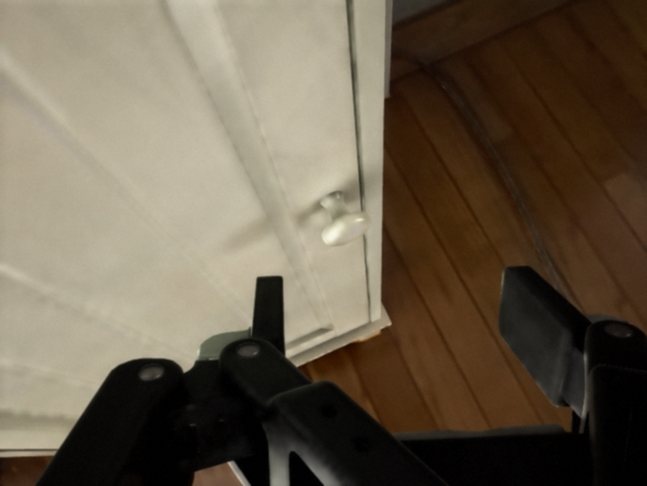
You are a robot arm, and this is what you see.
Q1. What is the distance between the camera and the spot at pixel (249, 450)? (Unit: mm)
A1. ~118 mm

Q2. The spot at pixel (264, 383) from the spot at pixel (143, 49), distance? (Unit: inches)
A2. ~4.8 in

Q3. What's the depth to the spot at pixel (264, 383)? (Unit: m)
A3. ~0.106 m

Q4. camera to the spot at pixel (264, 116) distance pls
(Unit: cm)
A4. ~22.4 cm

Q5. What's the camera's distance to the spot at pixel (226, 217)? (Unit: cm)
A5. ~30.4 cm

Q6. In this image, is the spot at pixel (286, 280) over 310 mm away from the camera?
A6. yes

